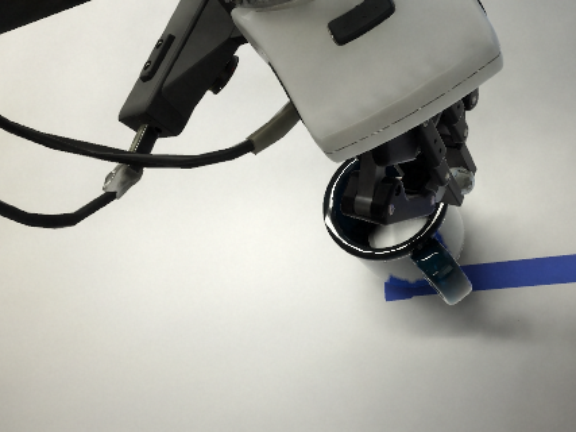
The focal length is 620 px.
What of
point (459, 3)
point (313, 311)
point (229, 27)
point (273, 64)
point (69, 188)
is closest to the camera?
point (459, 3)

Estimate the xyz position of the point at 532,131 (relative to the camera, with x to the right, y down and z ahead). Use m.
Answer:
(0.222, -0.077, 0.567)

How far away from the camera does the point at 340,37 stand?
0.647 feet

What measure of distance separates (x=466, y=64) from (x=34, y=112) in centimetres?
84.4

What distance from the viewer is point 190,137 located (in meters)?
0.75

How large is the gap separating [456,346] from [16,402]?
499 millimetres

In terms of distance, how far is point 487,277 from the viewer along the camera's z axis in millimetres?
532

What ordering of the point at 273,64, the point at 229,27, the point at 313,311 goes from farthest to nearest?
1. the point at 313,311
2. the point at 229,27
3. the point at 273,64

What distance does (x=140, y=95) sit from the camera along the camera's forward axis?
0.941 ft

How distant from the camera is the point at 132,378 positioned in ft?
2.12

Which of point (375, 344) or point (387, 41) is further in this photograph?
point (375, 344)

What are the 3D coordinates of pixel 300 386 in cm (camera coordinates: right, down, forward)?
(1.1, 15.6, 56.4)

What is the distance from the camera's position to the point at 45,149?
0.86m

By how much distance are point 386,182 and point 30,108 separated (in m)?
0.76

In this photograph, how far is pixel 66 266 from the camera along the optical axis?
0.75 m

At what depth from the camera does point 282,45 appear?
0.679 feet

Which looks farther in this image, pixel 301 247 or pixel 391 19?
pixel 301 247

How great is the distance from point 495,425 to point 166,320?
0.34 metres

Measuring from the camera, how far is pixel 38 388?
27.35 inches

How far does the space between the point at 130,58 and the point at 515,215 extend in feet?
1.86

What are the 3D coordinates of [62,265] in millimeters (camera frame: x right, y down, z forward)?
(-280, 61, 755)

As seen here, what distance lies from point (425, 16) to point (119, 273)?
23.09 inches

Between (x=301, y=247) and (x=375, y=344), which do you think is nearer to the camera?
(x=375, y=344)
